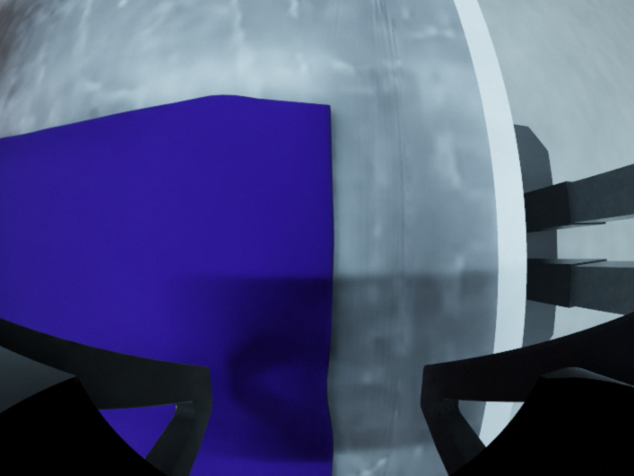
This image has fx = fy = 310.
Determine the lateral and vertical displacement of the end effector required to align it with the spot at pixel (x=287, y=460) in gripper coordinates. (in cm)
Left: 1.0 cm and down: 3.5 cm
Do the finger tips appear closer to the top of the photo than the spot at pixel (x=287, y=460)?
Yes
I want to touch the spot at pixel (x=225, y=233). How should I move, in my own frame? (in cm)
Left: 2.9 cm, up: 4.8 cm and forward: 0.9 cm
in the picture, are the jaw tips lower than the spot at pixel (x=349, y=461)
No
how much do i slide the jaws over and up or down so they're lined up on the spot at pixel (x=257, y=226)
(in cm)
Left: 1.9 cm and up: 5.0 cm
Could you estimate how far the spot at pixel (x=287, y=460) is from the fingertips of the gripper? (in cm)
3.8 cm
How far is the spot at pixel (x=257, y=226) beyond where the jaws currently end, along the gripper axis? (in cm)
0.9 cm
